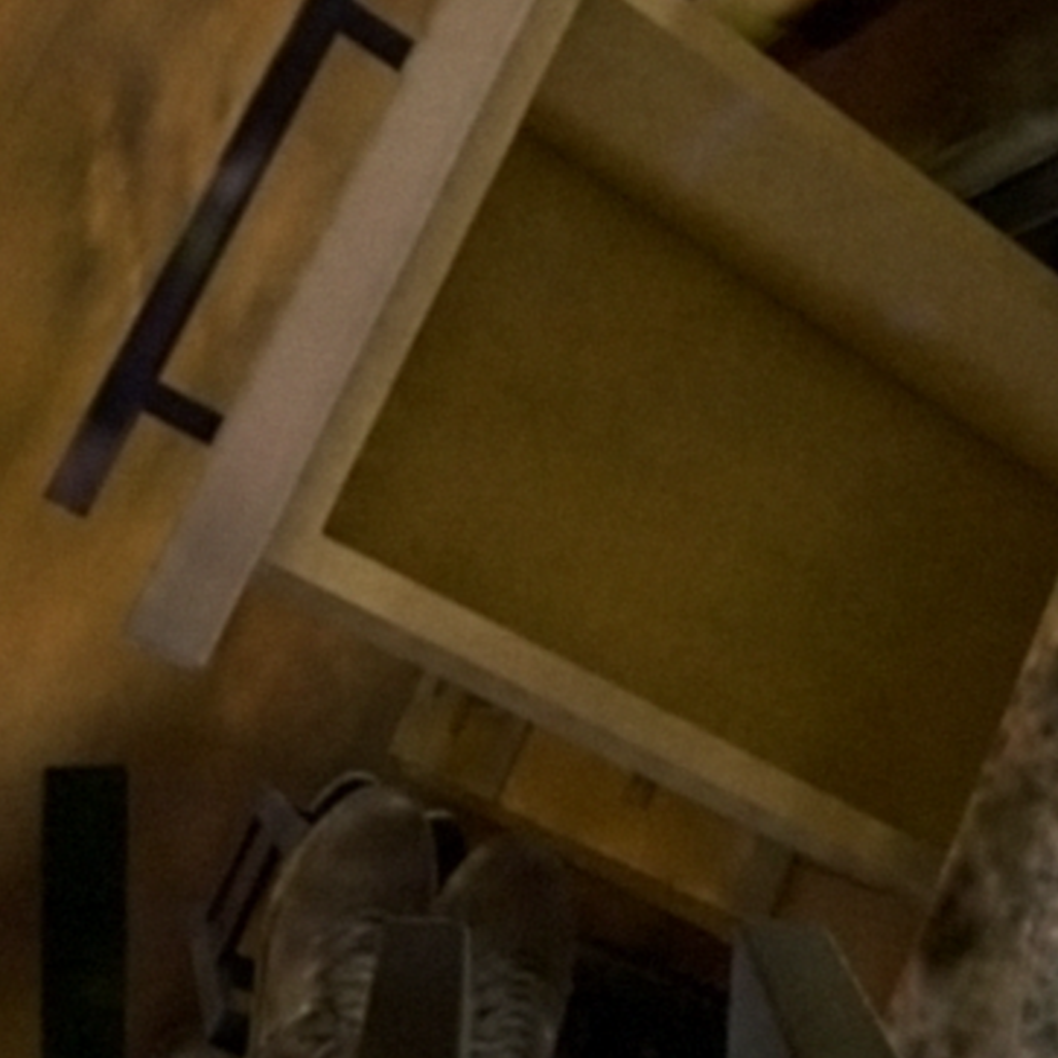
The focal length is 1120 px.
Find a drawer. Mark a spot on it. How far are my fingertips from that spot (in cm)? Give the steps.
Where the fingertips would meet: at (604, 1026), depth ≈ 9.7 cm
Drawer: at (520, 383), depth ≈ 35.9 cm
Ahead = object depth − fingertip depth = 35.9 − 9.7 = 26.2 cm
Right of the fingertips ≈ -0.6 cm
Down from the fingertips ≈ -12.0 cm
Total distance = √(ahead² + right² + down²) = √(26.2² + (-0.6)² + (-12.0)²) = 28.8 cm
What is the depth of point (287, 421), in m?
0.24
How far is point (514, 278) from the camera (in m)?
0.36
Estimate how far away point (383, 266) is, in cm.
25.1
